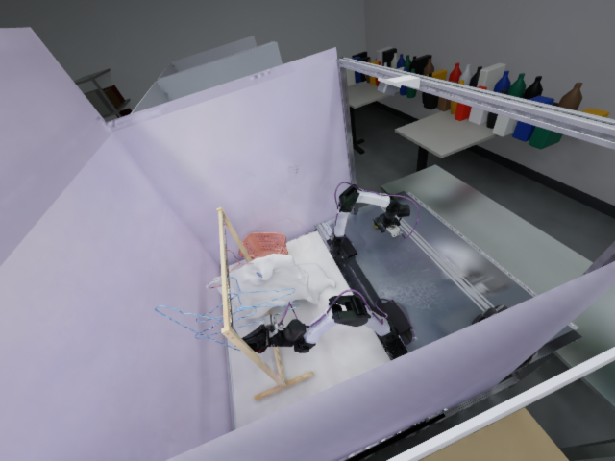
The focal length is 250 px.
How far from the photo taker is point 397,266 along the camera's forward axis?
1400 mm

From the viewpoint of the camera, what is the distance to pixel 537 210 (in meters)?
2.376

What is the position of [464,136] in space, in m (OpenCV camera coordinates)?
(1.410, -0.841, 2.200)

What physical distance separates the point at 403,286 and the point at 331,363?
539mm

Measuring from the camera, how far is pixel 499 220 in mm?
1512

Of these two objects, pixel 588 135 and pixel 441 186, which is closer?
pixel 588 135

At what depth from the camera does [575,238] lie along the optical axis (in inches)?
82.45

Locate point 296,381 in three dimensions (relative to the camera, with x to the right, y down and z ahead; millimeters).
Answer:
(-49, 670, 1086)

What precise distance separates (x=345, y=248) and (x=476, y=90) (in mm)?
1076

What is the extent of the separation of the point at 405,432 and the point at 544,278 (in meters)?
0.997

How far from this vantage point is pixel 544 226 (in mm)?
2243

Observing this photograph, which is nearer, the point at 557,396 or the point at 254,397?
the point at 254,397

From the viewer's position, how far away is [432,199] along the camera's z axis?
176.5 cm

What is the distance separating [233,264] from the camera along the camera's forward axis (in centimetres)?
169.9

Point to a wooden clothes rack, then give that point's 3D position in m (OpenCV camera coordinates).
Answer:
(228, 329), at (-0.219, 0.275, 0.678)

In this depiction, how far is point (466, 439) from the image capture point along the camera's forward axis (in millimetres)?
859

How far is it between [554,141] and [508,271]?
1.347 meters

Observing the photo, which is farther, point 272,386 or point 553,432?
point 553,432
